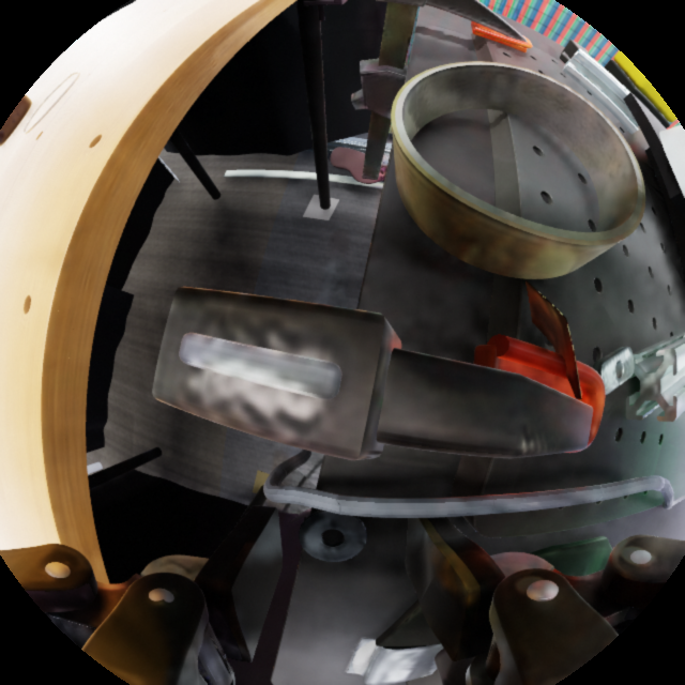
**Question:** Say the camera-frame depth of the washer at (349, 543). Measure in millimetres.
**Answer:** 72 millimeters

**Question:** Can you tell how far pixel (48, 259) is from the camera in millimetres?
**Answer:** 63 millimeters

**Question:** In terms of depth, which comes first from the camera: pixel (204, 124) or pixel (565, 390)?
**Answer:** Pixel (565, 390)

